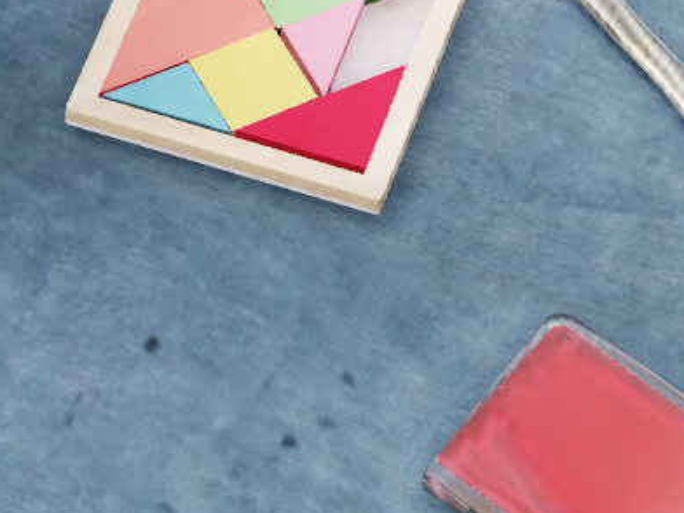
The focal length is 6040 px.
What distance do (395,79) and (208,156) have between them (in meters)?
0.074

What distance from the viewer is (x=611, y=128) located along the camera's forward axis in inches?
83.59

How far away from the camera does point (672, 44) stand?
84.55 inches

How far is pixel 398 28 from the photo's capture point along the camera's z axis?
2140mm

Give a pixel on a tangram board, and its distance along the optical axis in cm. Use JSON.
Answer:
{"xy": [407, 18], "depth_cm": 214.3}

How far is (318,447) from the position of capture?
2033 mm

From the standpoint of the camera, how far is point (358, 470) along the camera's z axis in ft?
6.655

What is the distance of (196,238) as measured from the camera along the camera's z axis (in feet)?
6.830

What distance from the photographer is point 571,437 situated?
2.031 meters

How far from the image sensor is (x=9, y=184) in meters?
2.090

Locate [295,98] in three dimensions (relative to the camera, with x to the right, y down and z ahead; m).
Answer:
(-0.016, -0.055, 2.110)

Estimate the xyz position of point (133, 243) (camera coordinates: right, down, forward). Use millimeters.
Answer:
(-72, -5, 2079)
